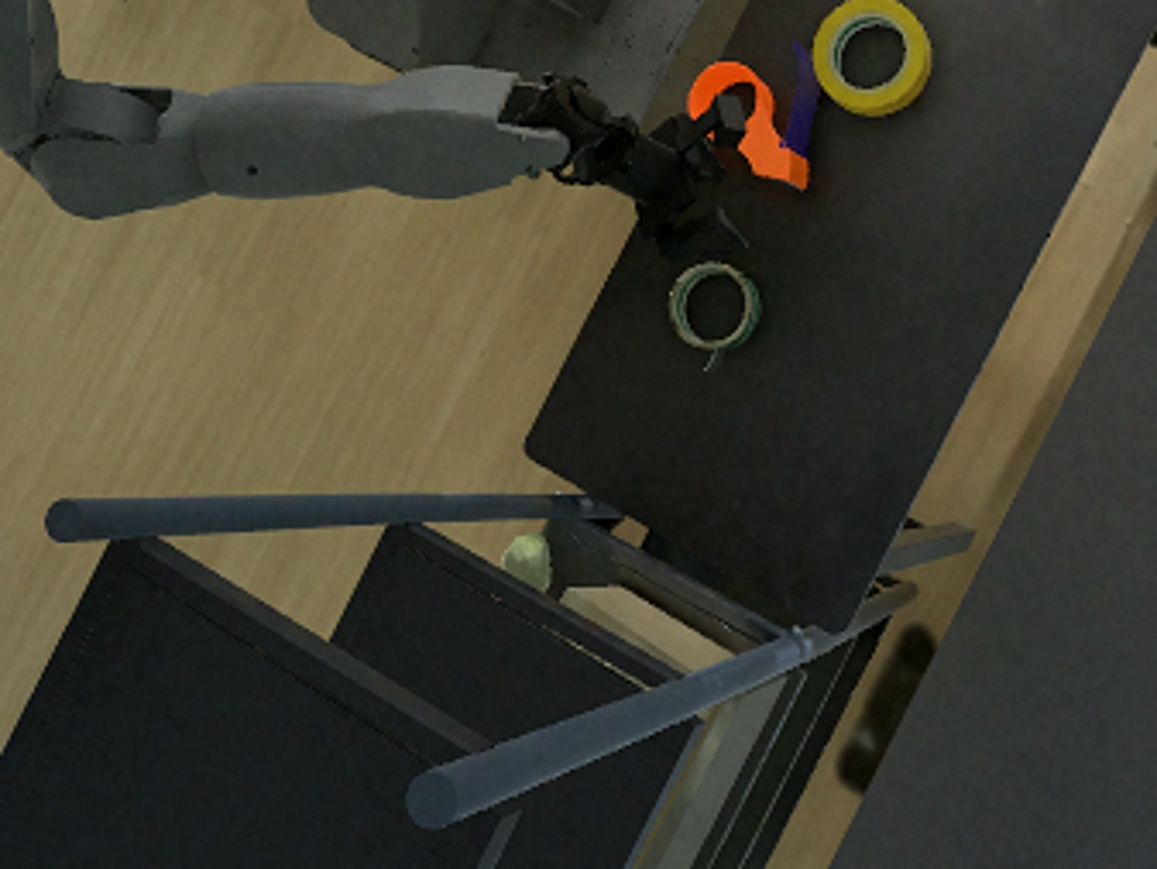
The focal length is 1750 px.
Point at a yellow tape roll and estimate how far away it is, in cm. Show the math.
Location: (829, 49)
Edge pixels: (831, 14), (912, 95)
Size in pixels = sqrt((912 - 831)^2 + (95 - 14)^2) = 115 px
Actual size ≈ 12.2 cm
Distance = focal length * actual size / size in pixels = 1750 * 12.2 / 115 = 185.7 cm
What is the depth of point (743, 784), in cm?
169.9
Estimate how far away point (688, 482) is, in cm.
181.8
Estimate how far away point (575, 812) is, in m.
1.37
